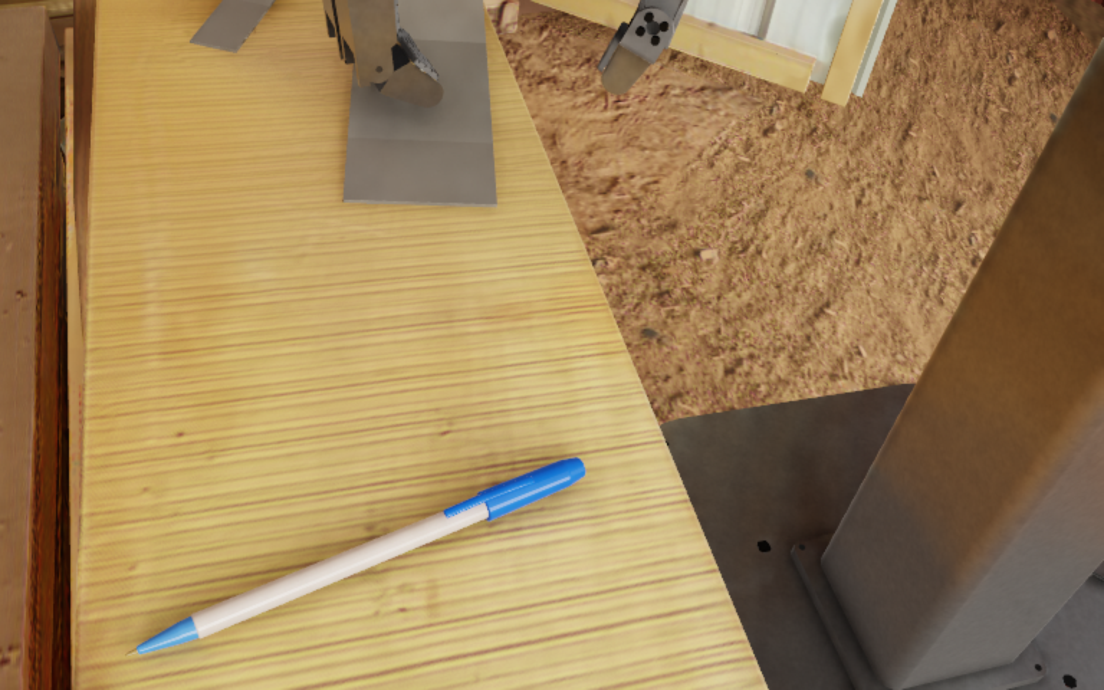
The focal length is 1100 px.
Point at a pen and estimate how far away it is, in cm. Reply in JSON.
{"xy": [190, 627], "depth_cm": 30.8}
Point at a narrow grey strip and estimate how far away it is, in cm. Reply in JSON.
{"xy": [246, 16], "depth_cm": 52.9}
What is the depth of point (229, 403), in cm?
37.1
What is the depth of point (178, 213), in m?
0.432
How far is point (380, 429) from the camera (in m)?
0.371
